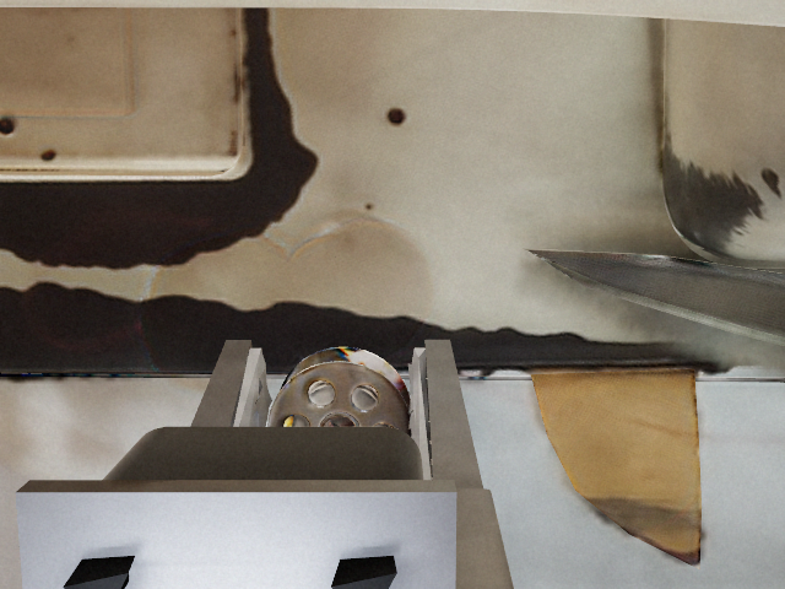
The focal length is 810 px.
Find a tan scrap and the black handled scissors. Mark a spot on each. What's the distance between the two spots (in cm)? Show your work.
Tan scrap: pixel (629, 461), depth ≈ 18.1 cm
Black handled scissors: pixel (705, 282), depth ≈ 17.0 cm
Difference across the image ≈ 4.2 cm
Depth difference = 18.1 - 17.0 = 1.1 cm
Straight-line distance = sqrt(difference across the image^2 + depth difference^2) = sqrt(4.2^2 + 1.1^2) = 4.3 cm
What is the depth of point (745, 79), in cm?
13.0
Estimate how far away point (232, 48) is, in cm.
17.3
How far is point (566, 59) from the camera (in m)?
0.168
